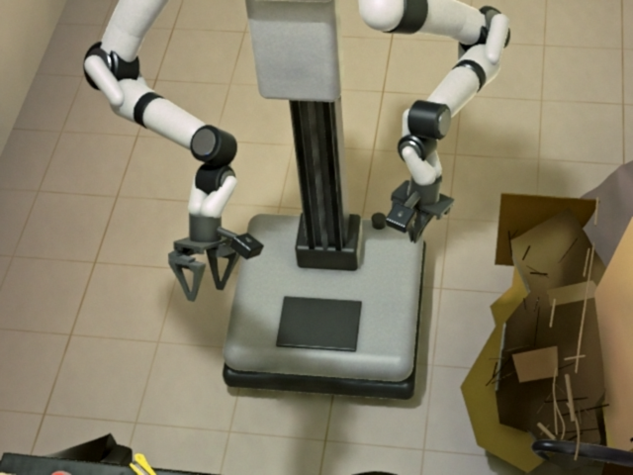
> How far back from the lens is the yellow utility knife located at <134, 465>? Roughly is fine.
2.0 m.
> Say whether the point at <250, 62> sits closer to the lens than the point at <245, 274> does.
No.
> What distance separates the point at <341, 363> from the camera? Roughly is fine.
2.8 m.
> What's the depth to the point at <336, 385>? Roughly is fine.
2.9 m.
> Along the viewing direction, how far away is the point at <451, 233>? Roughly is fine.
3.3 m.
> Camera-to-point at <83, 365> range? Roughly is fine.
3.1 m.
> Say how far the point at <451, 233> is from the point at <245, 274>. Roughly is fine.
0.6 m.
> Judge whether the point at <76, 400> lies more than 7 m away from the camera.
No.
